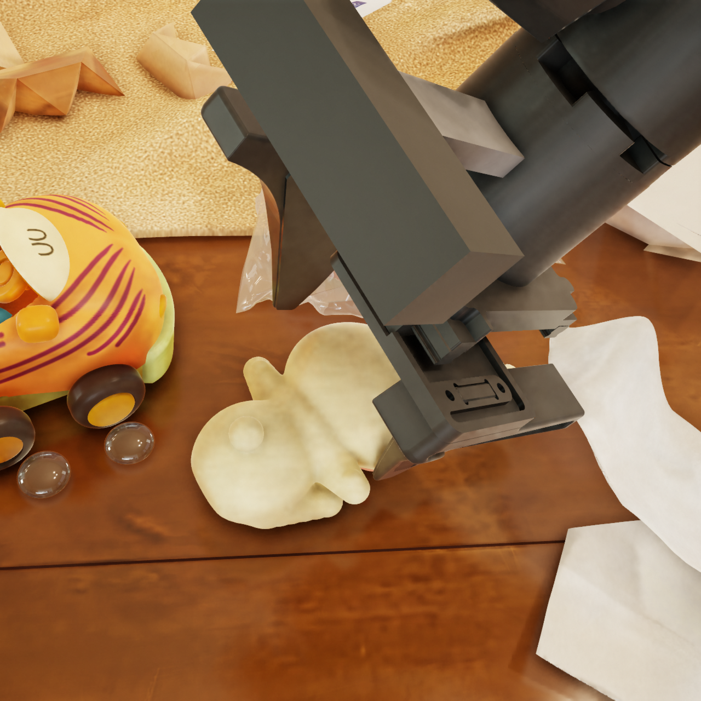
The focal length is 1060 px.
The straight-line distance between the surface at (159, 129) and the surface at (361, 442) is 20.3 cm.
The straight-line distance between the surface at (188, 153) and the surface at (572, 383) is 21.8 cm.
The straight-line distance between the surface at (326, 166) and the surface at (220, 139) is 8.8 cm.
